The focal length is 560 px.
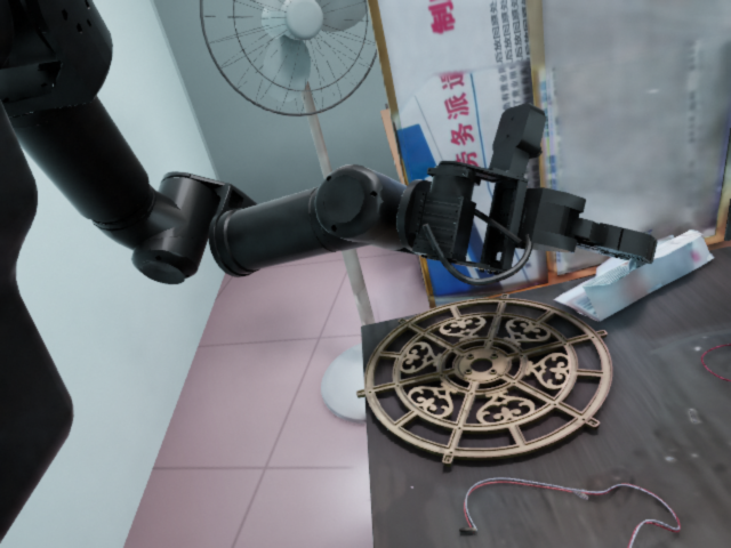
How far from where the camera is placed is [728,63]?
0.641m

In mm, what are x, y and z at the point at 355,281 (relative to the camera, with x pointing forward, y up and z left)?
(1582, -21, 28)

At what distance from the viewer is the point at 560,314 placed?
2.165ft

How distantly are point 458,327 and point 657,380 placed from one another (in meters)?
0.225

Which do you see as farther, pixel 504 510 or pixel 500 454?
pixel 500 454

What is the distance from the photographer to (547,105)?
25.19 inches

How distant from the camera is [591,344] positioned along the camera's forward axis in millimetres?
615

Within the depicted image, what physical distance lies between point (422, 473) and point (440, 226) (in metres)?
0.231

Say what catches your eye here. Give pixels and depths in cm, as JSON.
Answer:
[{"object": "standing floor fan", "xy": [290, 62], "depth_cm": 121.6}, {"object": "paper sheet", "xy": [680, 250], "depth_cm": 68.5}, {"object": "bronze lattice disc", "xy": [551, 402], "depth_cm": 54.6}]

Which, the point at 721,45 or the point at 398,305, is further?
the point at 398,305

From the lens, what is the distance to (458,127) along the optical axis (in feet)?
2.166

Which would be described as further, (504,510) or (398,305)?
(398,305)

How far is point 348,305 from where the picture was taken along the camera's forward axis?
87.48 inches

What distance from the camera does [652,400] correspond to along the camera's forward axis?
0.528 meters

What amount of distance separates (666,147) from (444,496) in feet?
1.669

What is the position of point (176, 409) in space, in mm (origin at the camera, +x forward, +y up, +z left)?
(1890, -461, 644)

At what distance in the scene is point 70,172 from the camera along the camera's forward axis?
0.534m

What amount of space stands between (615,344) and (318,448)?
1.143 m
